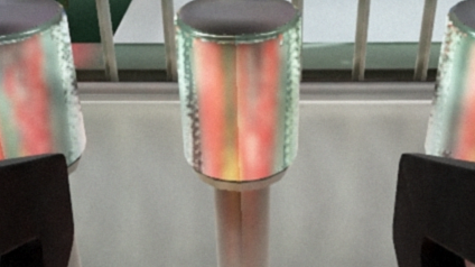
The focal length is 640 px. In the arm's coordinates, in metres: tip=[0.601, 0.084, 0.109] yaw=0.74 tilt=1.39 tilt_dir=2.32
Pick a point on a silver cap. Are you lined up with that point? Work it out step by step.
Silver cap: pixel (220, 48)
Where the gripper would land if lowered vertically: below the image
Gap right in the image: about -0.003 m
Gap up in the image: about 0.032 m
Image right, in the arm's axes = (cos(yaw), sin(yaw)) = (cos(0.74), sin(0.74)) = (0.738, 0.674)
Image up, in the arm's axes = (-sin(yaw), cos(yaw)) = (-0.674, 0.738)
Move = gap right * image right + gap up * image up = -0.003 * (0.738, 0.674) + 0.032 * (-0.674, 0.738) = (-0.024, 0.022) m
New position = tip + move = (0.601, 0.084) + (-0.024, 0.022) = (0.577, 0.106) m
Distance to move = sqrt((-0.024)^2 + 0.022^2) = 0.033 m
Lined up (within 0.02 m)? 0.033 >= 0.02, so no
